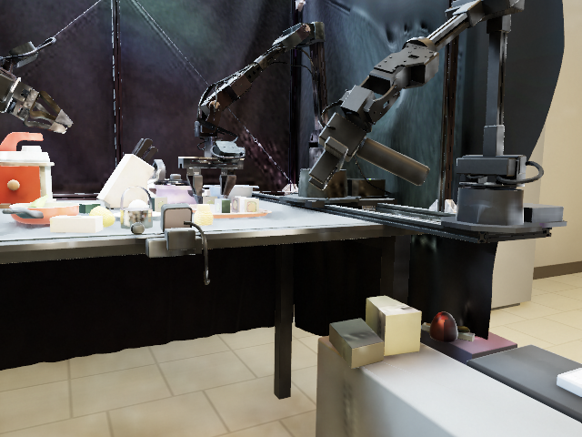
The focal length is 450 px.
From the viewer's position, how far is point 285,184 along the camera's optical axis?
1.68 m

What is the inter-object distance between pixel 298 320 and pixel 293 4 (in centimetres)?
114.2

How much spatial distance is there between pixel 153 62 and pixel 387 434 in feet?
4.03

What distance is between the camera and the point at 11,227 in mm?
786

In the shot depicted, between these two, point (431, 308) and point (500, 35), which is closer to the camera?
point (500, 35)

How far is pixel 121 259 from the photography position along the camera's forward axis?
1.46 meters

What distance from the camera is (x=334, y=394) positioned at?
92.6 centimetres

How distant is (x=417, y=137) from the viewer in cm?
111.7

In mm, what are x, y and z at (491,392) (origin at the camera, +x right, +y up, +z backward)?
(335, -291, -754)

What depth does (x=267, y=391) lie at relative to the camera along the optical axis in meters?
1.75

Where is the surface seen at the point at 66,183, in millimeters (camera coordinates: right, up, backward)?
(-666, 104, -1342)

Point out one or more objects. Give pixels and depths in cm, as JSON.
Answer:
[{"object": "pink tray", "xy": [262, 213], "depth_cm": 99.7}, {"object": "metal biscuit cutter", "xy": [127, 220], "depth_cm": 78.5}, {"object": "dark red rounded toy", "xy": [446, 332], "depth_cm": 96.4}, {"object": "box", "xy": [367, 352], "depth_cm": 84.5}]

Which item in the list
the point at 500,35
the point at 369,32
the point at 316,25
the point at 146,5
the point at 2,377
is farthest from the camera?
the point at 2,377

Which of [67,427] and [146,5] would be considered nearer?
[146,5]

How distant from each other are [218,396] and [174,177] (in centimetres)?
94.3

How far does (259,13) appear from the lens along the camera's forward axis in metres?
1.55

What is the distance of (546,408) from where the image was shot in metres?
0.71

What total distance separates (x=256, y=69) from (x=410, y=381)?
2.486ft
